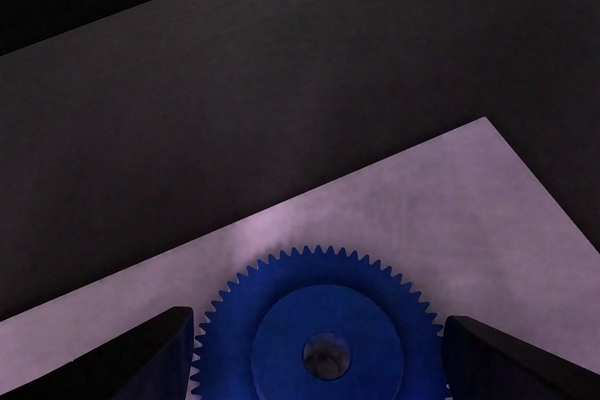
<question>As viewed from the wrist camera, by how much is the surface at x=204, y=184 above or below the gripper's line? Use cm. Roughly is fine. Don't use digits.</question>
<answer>Up: two centimetres.</answer>
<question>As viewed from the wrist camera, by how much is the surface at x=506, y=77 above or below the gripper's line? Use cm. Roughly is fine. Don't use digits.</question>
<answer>Up: five centimetres.</answer>
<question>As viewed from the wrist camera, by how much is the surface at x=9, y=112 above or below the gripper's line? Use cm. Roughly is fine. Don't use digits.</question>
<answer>Up: four centimetres.</answer>
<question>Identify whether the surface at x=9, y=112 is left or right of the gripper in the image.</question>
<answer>Left.</answer>
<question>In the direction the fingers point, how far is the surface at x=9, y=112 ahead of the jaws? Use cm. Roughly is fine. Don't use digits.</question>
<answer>Eight centimetres.</answer>
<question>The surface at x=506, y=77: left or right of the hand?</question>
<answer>Right.</answer>
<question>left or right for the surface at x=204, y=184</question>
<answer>Left.</answer>
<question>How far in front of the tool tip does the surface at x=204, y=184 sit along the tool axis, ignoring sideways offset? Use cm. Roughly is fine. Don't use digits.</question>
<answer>Six centimetres.</answer>
